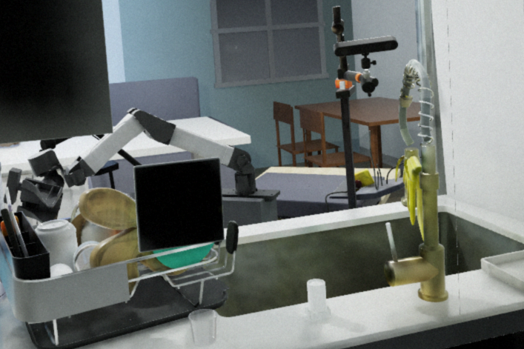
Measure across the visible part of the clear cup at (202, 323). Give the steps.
Real size ≈ 5.7 cm
Edge pixels: (202, 309), (202, 346)
Size in the image = 346 − 309 = 37 px
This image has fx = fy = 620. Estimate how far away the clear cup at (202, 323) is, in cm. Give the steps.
Distance from the camera = focal length × real size ÷ size in the image = 620 × 5.7 ÷ 37 = 95.5 cm
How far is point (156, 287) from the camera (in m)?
1.199
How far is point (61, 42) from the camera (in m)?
0.824
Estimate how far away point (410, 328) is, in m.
0.973
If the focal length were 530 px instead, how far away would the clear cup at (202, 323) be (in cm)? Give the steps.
Distance from the camera = focal length × real size ÷ size in the image = 530 × 5.7 ÷ 37 = 81.6 cm
